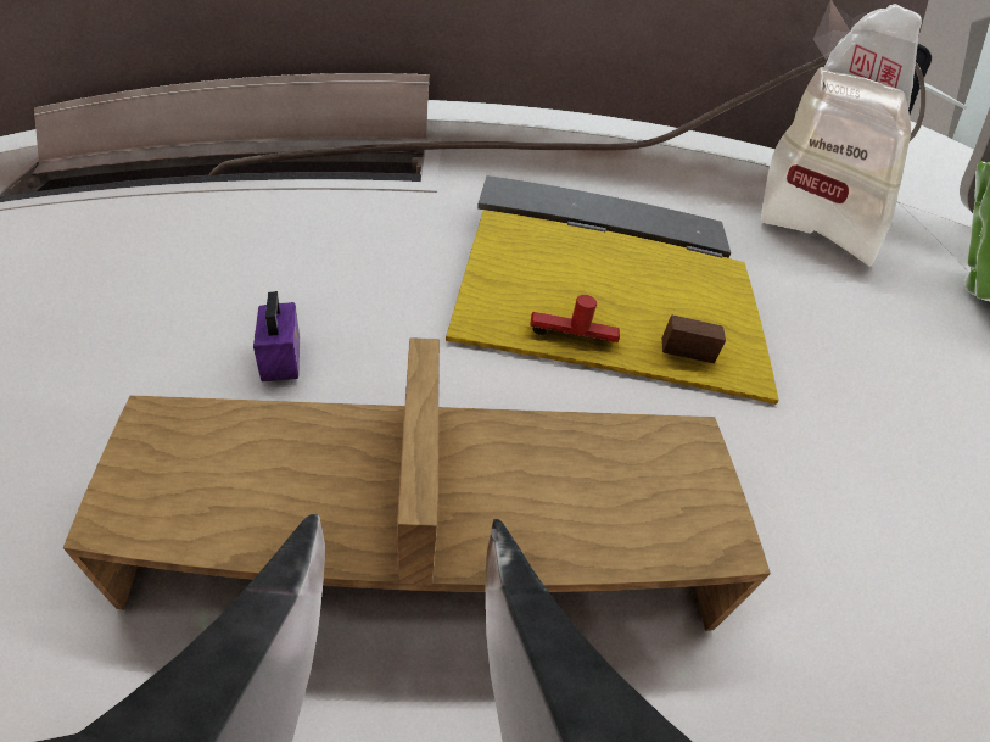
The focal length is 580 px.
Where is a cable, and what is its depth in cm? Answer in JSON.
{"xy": [326, 150], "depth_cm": 39.6}
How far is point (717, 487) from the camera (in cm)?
15.3
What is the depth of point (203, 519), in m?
0.141
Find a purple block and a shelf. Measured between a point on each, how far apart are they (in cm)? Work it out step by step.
Purple block: at (285, 329), depth ≈ 22.4 cm
Shelf: at (250, 495), depth ≈ 14.7 cm
Offset across the image ≈ 5.4 cm
Depth offset = 22.4 - 14.7 = 7.7 cm
Straight-line distance = sqrt(offset across the image^2 + depth offset^2) = sqrt(5.4^2 + 7.7^2) = 9.4 cm
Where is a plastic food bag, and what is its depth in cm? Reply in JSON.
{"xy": [845, 141], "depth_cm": 29.1}
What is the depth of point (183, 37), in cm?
40.3
